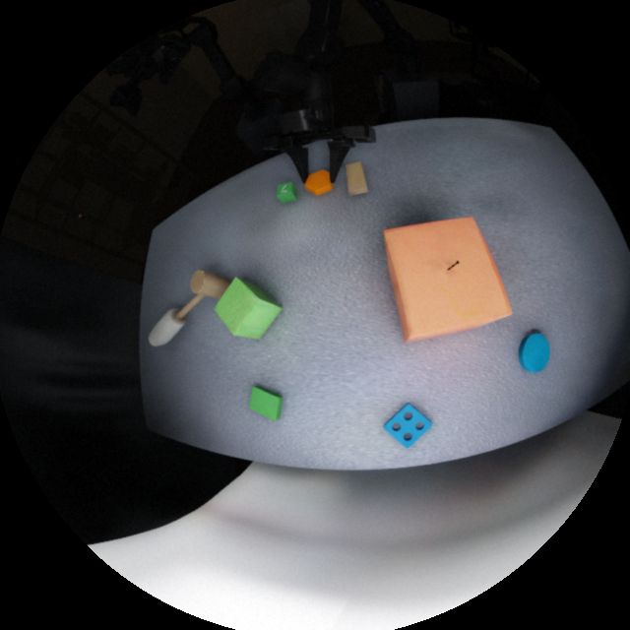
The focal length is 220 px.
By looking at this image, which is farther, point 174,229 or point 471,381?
point 174,229

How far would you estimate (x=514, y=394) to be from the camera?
0.640ft

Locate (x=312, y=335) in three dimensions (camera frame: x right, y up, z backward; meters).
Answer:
(-0.003, -0.028, -0.306)

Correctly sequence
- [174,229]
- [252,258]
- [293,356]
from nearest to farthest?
[293,356] → [252,258] → [174,229]

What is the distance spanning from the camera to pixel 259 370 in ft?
1.069

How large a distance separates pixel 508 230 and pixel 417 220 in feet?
0.485

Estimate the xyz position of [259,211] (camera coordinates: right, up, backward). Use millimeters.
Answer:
(-106, 197, -385)

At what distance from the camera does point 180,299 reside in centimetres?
42.4

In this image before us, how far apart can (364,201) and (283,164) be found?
211 millimetres

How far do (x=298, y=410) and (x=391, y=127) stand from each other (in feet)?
1.784

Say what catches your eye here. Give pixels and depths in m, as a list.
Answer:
- blue round disc (531, 346): 0.186 m
- small tan rectangular block (357, 181): 0.311 m
- blue square block (410, 428): 0.230 m
- orange cube block (469, 281): 0.160 m
- wooden mallet (200, 282): 0.310 m
- orange hexagonal block (315, 183): 0.334 m

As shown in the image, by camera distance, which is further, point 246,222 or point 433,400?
point 246,222

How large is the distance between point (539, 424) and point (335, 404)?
12.04 inches

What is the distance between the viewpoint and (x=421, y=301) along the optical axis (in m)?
0.173

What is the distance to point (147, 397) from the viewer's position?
431 mm

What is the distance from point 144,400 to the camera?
436mm

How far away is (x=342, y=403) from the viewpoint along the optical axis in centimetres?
27.6

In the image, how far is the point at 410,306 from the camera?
0.176m
